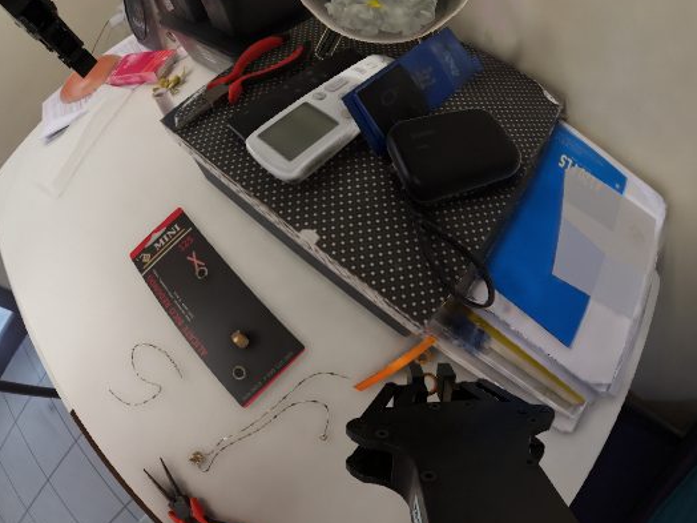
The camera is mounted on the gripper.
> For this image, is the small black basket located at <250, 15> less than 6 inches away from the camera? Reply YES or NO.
NO
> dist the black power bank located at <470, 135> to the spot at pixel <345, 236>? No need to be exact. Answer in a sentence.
The black power bank located at <470, 135> and the spot at pixel <345, 236> are 4 inches apart.
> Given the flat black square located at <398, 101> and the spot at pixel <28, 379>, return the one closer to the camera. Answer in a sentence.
Comparing the flat black square located at <398, 101> with the spot at pixel <28, 379>, the nearer to the camera is the flat black square located at <398, 101>.
